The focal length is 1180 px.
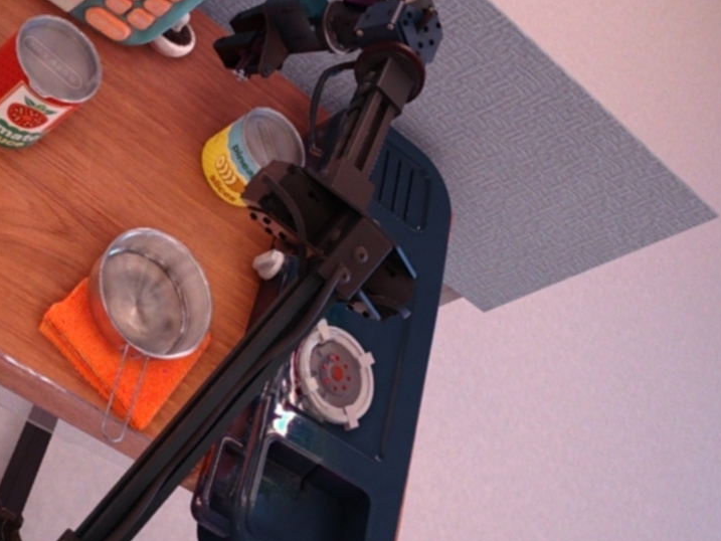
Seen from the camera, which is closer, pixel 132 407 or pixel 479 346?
pixel 132 407

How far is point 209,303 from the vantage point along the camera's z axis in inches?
34.69

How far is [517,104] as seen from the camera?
3.519ft

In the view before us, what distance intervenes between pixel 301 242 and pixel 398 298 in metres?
0.073

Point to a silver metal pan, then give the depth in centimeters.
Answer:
[157,320], 87.5 centimeters

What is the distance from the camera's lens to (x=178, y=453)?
1.961ft

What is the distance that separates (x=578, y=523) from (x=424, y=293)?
1.452 metres

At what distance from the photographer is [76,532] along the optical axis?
59.8 centimetres

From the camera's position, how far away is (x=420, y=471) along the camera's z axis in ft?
6.884

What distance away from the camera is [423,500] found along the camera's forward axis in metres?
2.079

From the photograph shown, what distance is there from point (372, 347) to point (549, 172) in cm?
27.9

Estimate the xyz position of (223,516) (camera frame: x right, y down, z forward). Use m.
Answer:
(-0.096, 0.173, 0.829)

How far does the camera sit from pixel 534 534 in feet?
7.406

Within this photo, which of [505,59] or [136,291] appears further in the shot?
[505,59]

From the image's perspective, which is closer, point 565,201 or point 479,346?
point 565,201

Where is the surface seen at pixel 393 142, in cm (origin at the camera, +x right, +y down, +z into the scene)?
(3.0, -11.8, 109.0)

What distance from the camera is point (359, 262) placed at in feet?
2.011

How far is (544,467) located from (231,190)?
1528 mm
